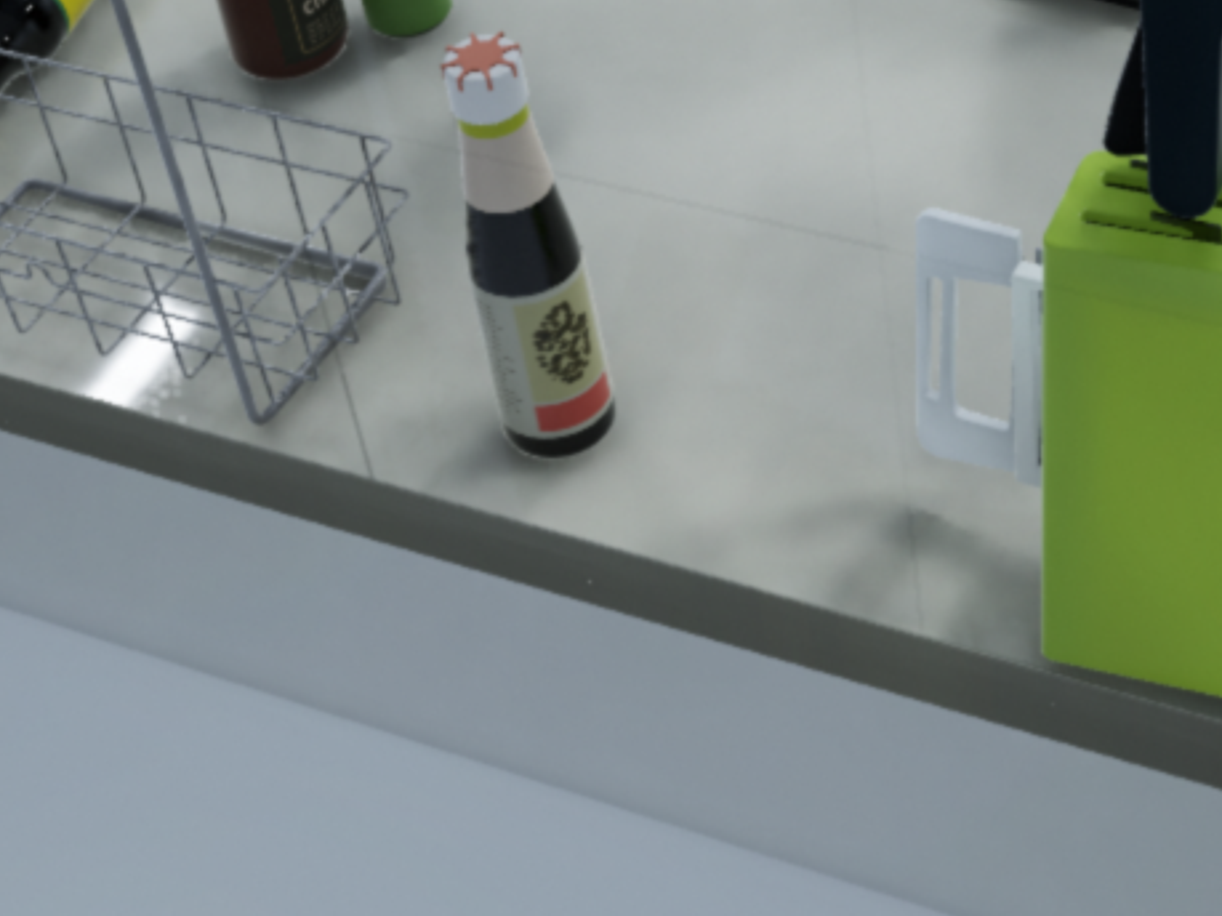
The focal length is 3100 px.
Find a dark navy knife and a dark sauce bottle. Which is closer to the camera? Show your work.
Dark navy knife: at (1191, 161), depth ~ 97.0 cm
Dark sauce bottle: at (539, 275), depth ~ 121.0 cm
Compare the depths: 97.0 < 121.0
Answer: dark navy knife
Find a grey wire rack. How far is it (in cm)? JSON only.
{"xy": [211, 280], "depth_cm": 125.7}
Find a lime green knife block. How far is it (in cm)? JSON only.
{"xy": [1156, 448], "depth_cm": 105.4}
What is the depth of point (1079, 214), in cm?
101.4
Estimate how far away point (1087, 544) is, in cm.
110.4
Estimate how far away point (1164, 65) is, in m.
0.948
